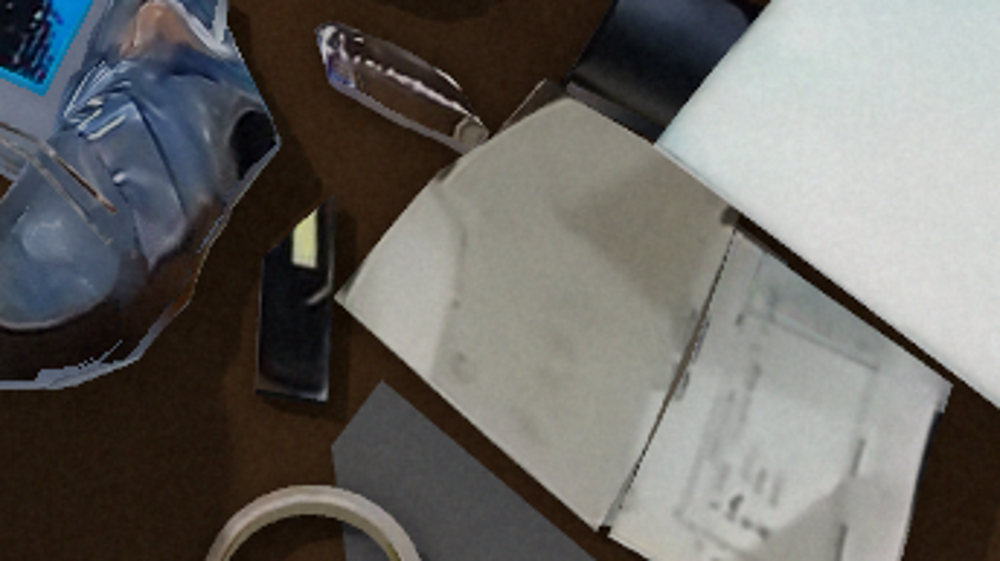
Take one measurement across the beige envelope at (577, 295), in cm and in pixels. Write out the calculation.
Physical size: about 13.0 cm
Edge pixels: (435, 177), (674, 376)
Apparent size = sqrt((674 - 435)^2 + (376 - 177)^2) = 311 px
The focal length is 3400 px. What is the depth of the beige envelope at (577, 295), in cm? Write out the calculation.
Depth = focal length * physical size / apparent size = 3400 * 13.0 / 311 = 142.1 cm
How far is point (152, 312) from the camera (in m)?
1.398
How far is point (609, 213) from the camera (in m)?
1.445
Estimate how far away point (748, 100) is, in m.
1.417
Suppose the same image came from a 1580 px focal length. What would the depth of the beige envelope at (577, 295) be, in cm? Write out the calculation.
Depth = focal length * physical size / apparent size = 1580 * 13.0 / 311 = 66.0 cm
